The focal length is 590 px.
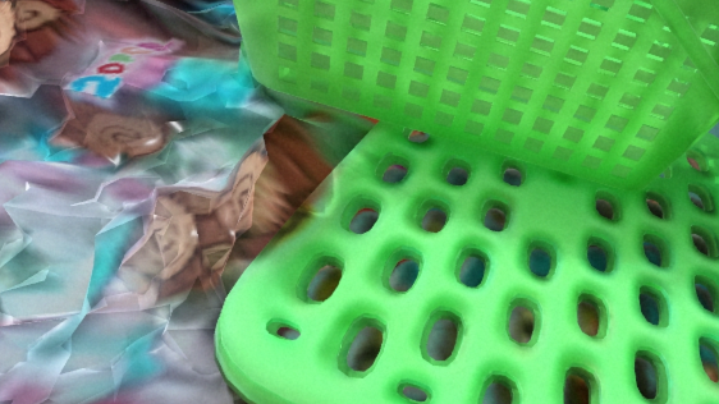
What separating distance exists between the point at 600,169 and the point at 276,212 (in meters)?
0.11

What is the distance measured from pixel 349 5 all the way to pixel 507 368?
11.5 cm

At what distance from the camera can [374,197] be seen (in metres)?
0.18

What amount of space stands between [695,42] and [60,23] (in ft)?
0.69

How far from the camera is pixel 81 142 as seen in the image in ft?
0.74

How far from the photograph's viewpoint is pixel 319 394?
131 mm

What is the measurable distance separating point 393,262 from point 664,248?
9.8 centimetres

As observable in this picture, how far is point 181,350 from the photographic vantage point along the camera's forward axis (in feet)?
0.53

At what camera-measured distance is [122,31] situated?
25.0 centimetres

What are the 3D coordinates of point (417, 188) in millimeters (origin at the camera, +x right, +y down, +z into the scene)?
(20, -4, 190)

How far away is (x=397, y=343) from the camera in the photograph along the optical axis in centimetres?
14.3

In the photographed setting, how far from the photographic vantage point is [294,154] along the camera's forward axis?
0.577 feet

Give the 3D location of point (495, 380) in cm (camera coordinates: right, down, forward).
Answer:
(3.5, 4.5, 14.5)

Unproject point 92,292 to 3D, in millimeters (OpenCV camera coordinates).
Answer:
(-70, 24, 173)

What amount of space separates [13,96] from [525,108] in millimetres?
171

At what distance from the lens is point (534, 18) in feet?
0.55

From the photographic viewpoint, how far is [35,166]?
19.0 centimetres

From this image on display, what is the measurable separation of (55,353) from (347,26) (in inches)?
4.67
